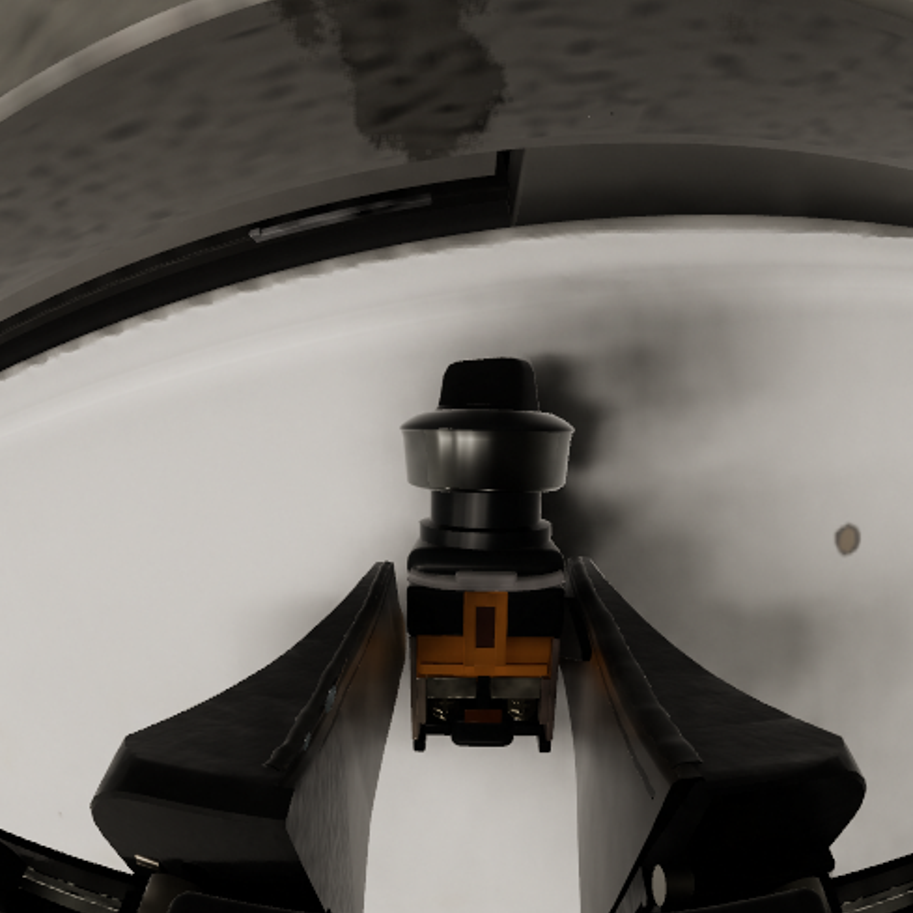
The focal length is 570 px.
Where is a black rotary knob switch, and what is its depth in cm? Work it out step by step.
Position in the image: (493, 650)
Edge pixels: (487, 358), (487, 746)
Apparent span = 746 - 358 = 388 px
Actual span ~ 7.3 cm
Depth = focal length * actual span / apparent span = 570 * 7.3 / 388 = 10.7 cm
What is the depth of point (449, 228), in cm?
13.0
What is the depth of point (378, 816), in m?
0.14
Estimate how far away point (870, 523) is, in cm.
12.8
